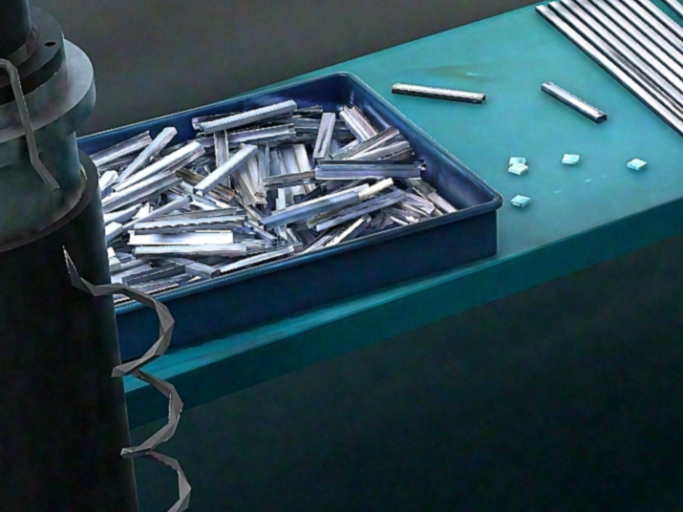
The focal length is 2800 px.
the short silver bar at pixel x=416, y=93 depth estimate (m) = 2.27
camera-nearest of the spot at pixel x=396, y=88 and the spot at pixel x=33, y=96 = spot at pixel x=33, y=96
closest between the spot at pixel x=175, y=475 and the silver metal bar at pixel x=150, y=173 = silver metal bar at pixel x=150, y=173
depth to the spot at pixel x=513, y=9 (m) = 2.42
